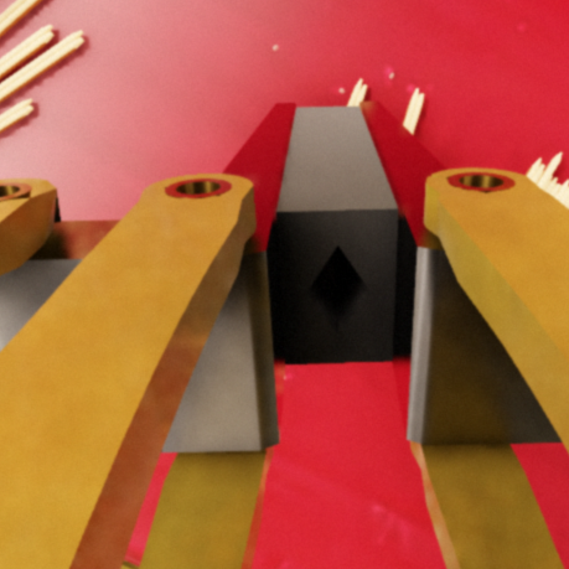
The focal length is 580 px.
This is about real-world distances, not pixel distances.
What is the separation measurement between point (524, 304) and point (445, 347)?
2.4 centimetres

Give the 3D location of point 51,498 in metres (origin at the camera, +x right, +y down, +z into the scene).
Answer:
(-0.008, 0.007, 0.021)

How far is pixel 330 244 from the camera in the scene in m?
0.065

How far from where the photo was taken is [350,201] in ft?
0.218

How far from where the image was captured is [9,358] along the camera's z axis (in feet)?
0.096

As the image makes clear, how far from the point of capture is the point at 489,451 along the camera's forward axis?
59 mm

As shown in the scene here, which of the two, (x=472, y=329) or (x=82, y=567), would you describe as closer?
(x=82, y=567)

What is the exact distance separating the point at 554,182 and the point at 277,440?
0.098 meters

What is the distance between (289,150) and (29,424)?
2.79 inches

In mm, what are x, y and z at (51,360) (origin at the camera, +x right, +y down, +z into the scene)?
(-11, 4, 29)

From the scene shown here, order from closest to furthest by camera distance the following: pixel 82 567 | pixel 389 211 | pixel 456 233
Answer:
pixel 82 567
pixel 456 233
pixel 389 211

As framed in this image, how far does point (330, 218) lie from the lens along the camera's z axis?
0.210ft

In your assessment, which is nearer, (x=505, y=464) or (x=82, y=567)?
(x=82, y=567)

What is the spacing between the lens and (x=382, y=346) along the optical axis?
0.234 ft

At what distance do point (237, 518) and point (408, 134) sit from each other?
6.5 cm

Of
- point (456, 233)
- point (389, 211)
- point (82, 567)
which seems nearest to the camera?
point (82, 567)

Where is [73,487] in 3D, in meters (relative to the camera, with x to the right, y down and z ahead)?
(-0.007, 0.007, 0.021)

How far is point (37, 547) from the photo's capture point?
19 mm

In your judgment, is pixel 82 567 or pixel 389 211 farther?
pixel 389 211

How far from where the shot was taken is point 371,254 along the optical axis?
0.216 ft

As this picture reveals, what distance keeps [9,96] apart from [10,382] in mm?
127

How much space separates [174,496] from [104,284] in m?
0.029

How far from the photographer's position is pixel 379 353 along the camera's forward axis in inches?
2.82
